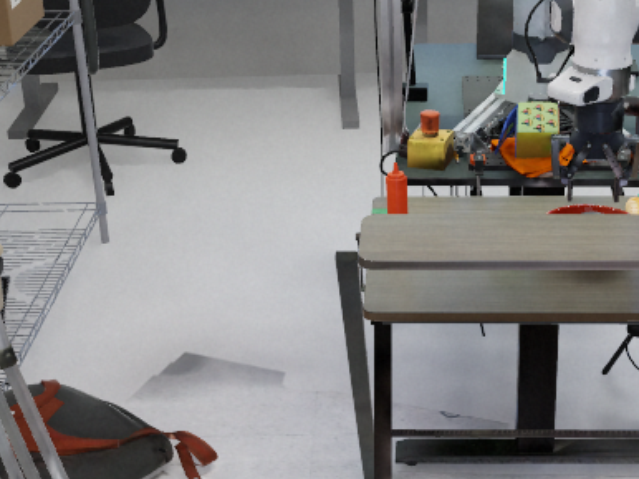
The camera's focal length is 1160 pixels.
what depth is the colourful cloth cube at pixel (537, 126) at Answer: ~2.11 meters.
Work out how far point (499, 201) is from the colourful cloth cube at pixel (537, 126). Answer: ~0.17 meters.
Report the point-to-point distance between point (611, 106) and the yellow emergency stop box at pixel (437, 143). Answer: ~0.52 meters.
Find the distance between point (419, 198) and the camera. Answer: ~2.07 meters.
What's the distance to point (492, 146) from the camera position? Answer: ~2.23 meters.
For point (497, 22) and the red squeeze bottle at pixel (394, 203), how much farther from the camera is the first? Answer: ~0.90 meters.
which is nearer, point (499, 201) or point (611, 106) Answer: Point (611, 106).
